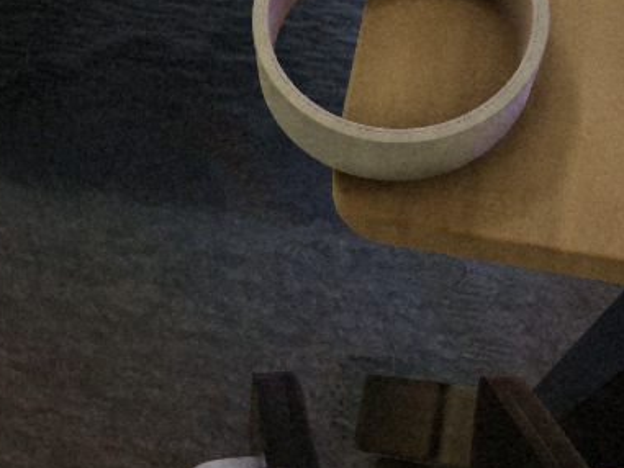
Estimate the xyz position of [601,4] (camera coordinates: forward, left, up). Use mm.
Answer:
(313, -91, 73)

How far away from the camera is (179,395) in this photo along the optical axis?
3.385ft

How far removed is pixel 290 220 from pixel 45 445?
37.0 centimetres

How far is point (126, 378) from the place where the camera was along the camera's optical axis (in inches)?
40.90

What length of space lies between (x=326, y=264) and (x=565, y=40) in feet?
2.57

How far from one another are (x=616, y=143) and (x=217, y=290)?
809 millimetres

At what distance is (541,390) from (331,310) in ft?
1.02

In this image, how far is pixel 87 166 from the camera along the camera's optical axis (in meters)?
1.13

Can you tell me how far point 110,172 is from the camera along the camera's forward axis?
113.1 centimetres

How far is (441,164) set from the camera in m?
0.28

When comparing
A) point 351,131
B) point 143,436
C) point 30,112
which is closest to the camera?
point 351,131

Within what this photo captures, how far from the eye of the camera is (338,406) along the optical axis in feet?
3.37

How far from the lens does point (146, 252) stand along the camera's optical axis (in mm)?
1093

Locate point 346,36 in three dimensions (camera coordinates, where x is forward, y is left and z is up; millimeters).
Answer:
(1194, -42, 242)

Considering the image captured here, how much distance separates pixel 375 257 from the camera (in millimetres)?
1087

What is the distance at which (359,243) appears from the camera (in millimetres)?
1094

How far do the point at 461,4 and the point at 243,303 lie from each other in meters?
0.78

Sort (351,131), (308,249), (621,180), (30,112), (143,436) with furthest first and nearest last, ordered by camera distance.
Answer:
(30,112) → (308,249) → (143,436) → (621,180) → (351,131)

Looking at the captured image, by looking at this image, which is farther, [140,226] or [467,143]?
[140,226]

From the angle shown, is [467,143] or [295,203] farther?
[295,203]

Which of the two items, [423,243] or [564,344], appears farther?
[564,344]

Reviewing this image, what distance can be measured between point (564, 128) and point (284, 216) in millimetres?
817

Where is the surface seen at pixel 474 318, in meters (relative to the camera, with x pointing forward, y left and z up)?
(1.060, -0.175, -0.092)
